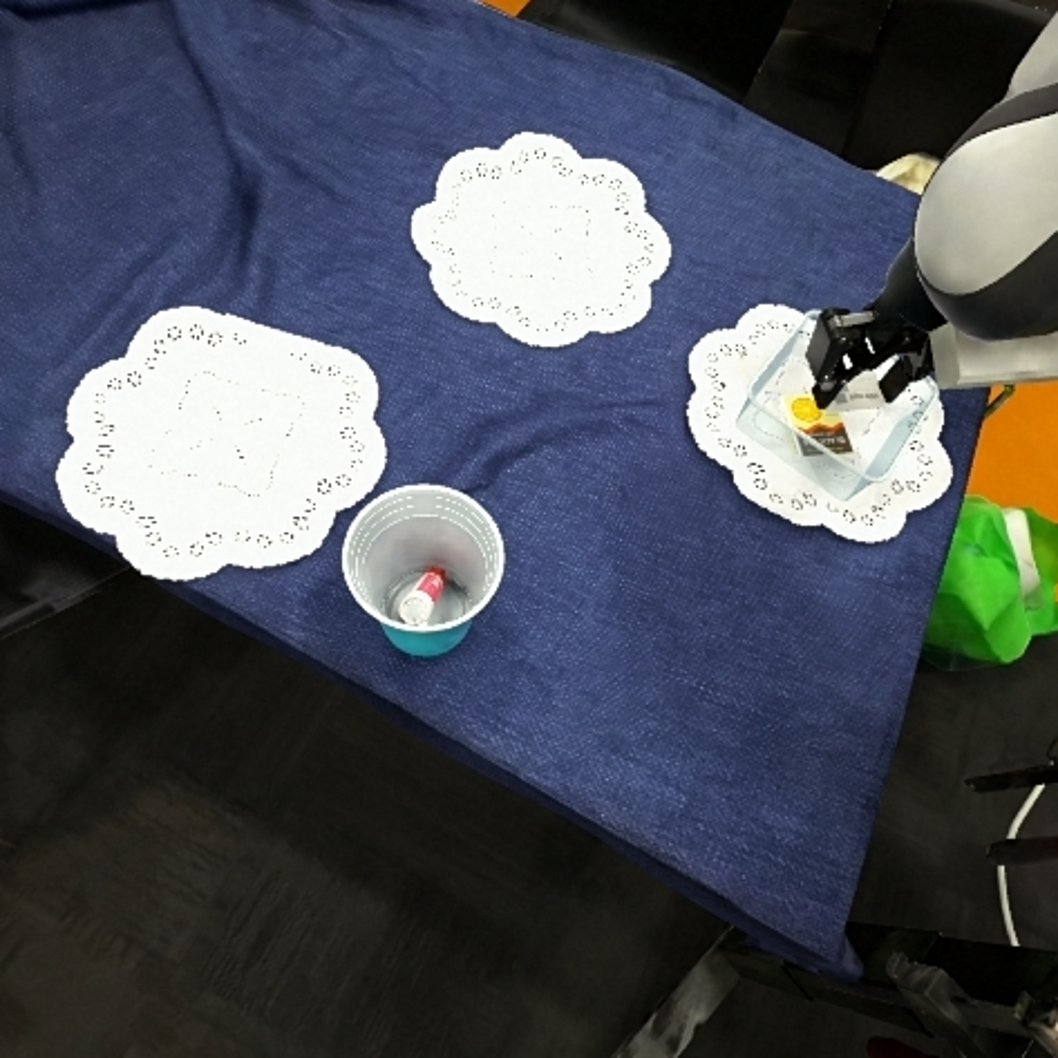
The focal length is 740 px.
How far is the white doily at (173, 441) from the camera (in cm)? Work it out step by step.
True size ≈ 24.4 cm
Edges: (69, 415), (368, 490)
Apparent size = √((368 − 69)² + (490 − 415)²) = 308 px
Distance from the camera = focal length × true size ÷ apparent size = 740 × 24.4 ÷ 308 = 58.6 cm
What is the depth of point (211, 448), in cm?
59.5
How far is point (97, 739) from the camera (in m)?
1.17
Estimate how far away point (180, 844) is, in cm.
111.7
